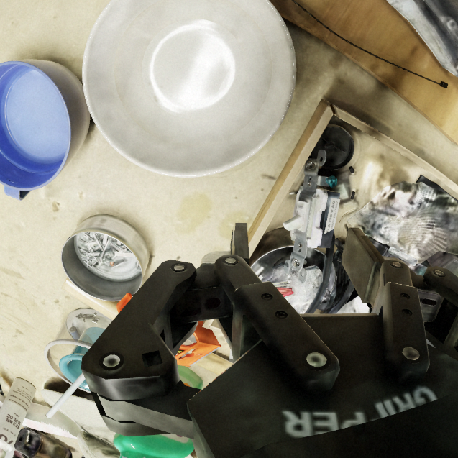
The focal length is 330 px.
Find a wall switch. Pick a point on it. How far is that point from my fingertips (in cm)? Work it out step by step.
Where the fingertips would meet: pixel (295, 239), depth ≈ 16.9 cm
Wall switch: pixel (321, 216), depth ≈ 25.0 cm
Forward = object depth − fingertip depth = 25.0 − 16.9 = 8.1 cm
Right of the fingertips ≈ 3.5 cm
Down from the fingertips ≈ -1.9 cm
Straight-line distance = √(forward² + right² + down²) = √(8.1² + 3.5² + (-1.9)²) = 9.0 cm
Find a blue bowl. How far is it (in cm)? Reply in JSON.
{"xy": [39, 134], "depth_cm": 25.0}
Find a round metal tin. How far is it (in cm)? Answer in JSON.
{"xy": [88, 278], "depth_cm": 32.8}
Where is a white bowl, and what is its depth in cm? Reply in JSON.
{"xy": [205, 90], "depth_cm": 23.6}
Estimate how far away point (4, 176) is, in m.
0.23
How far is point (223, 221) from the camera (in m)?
0.31
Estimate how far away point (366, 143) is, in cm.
25.8
